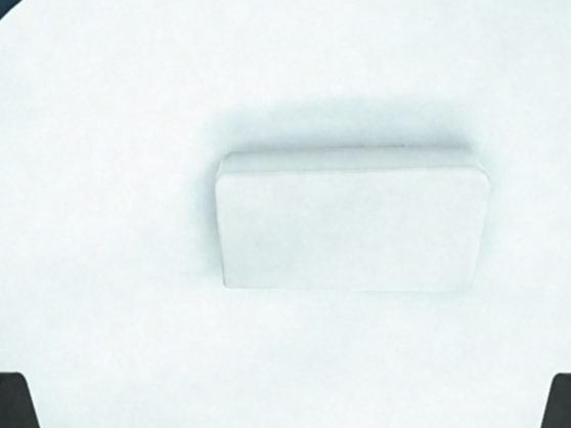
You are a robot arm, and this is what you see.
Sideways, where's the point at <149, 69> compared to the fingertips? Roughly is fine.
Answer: 1 inch to the left.
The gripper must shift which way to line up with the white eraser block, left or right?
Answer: Right.
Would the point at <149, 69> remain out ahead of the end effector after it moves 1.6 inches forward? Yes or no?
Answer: No.
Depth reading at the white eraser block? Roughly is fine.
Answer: 4 inches.
